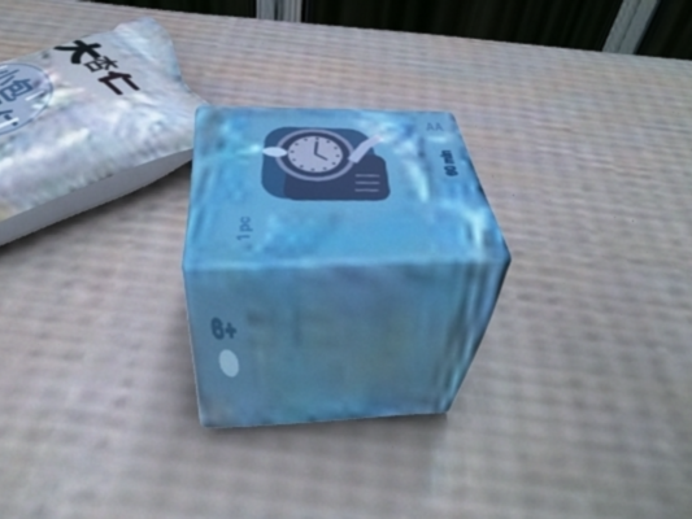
the small blue box @ x=297, y=267 depth (from camera) - 16.0 cm.
the point at x=564, y=123 depth - 36.1 cm.
the point at x=174, y=88 vs the point at x=73, y=132 closest - The point at x=73, y=132.
depth to the point at x=522, y=475 - 21.3 cm.
camera depth of the point at x=282, y=140 - 19.3 cm.
measured depth of the point at x=555, y=279 - 27.6 cm.
Euclidean the point at x=282, y=140–the small blue box @ x=297, y=267 - 5.1 cm.
